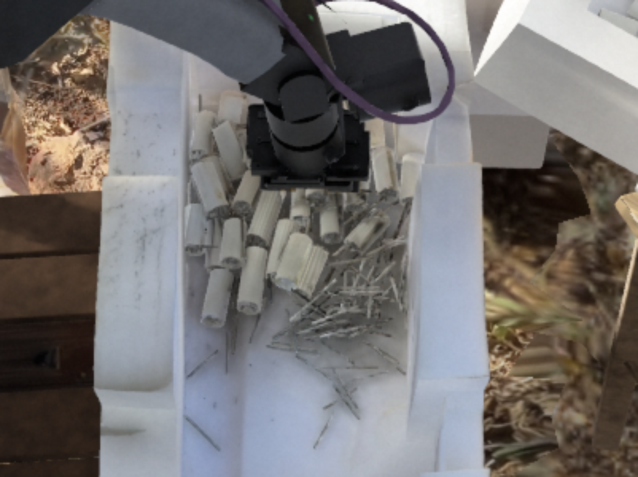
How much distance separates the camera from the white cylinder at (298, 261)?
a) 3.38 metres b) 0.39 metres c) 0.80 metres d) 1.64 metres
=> d
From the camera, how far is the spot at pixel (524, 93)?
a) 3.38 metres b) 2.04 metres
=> b
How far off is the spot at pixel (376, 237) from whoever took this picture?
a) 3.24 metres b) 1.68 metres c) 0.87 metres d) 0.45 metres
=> b
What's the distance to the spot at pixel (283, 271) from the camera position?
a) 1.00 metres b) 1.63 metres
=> b
